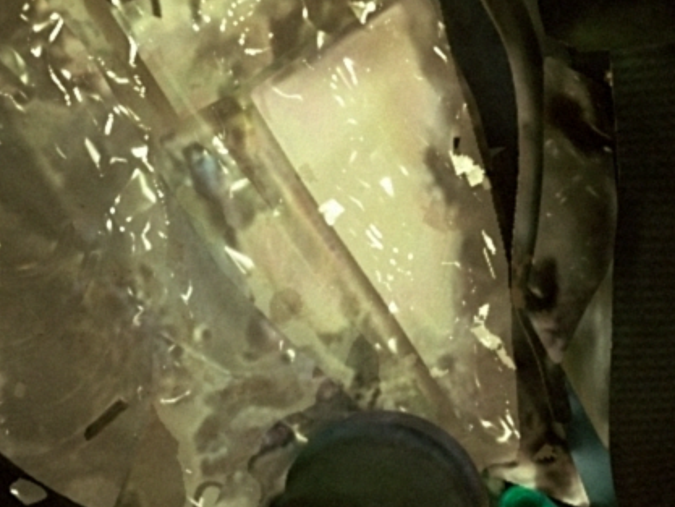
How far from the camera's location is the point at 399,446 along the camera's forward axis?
0.579 ft

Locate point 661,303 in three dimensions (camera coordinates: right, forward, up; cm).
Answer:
(5.5, 15.3, -0.8)

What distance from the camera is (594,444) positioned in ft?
0.798

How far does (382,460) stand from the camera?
17.8 cm

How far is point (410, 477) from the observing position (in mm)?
176

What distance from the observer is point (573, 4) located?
142 mm

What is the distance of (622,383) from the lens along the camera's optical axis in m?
0.157

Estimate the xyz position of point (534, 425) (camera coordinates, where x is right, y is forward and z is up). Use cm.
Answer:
(4.4, 20.2, -3.7)

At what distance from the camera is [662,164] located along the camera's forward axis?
14.6 centimetres

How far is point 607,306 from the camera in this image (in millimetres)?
172

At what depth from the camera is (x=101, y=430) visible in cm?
16.8

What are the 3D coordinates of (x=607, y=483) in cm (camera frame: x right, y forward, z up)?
(7.2, 24.2, -6.0)
